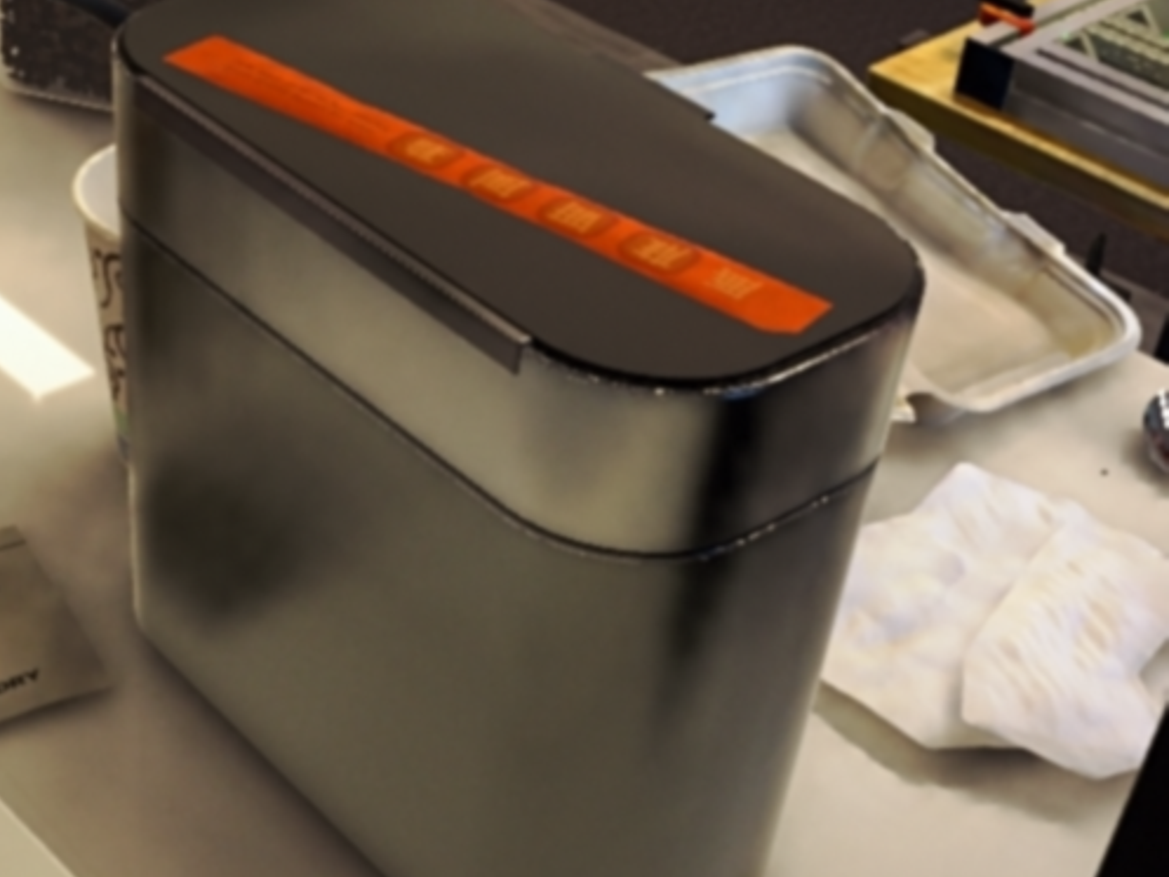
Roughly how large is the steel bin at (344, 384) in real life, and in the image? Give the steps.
Real span ≈ 24.9 cm
Edge pixels: (337, 831), (555, 37)
Span in pixels = √((555 - 337)² + (831 - 37)²) = 823 px
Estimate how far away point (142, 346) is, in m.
0.60
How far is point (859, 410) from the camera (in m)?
0.48
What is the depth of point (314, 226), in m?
0.50
